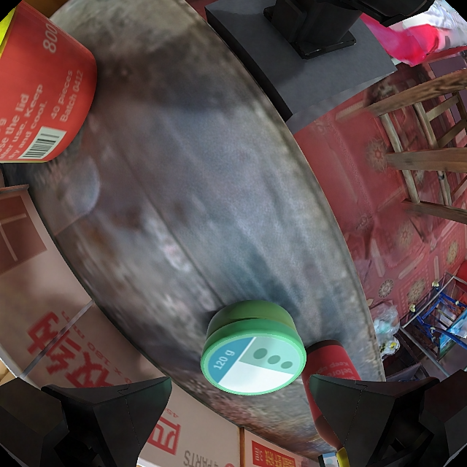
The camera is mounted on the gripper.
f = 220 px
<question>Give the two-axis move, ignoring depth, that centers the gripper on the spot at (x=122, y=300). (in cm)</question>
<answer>Slide 11.7 centimetres to the left and 3.3 centimetres up.</answer>
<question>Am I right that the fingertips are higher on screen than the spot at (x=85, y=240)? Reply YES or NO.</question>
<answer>NO.</answer>
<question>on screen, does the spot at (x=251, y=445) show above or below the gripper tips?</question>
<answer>The spot at (x=251, y=445) appears below the gripper tips in the photo.</answer>
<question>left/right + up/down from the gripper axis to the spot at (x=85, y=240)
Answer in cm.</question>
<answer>In the end effector's frame, pointing the fingers straight at the spot at (x=85, y=240) calls for a shift of 14.9 centimetres to the left and 9.2 centimetres up.</answer>
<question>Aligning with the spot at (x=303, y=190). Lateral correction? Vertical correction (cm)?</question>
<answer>5.1 centimetres to the right and 13.1 centimetres up to line up with the spot at (x=303, y=190).</answer>
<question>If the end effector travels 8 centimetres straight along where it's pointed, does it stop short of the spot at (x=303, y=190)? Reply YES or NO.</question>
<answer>NO</answer>
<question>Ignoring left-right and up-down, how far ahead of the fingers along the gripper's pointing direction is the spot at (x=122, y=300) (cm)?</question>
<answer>About 8.1 centimetres along the axis.</answer>
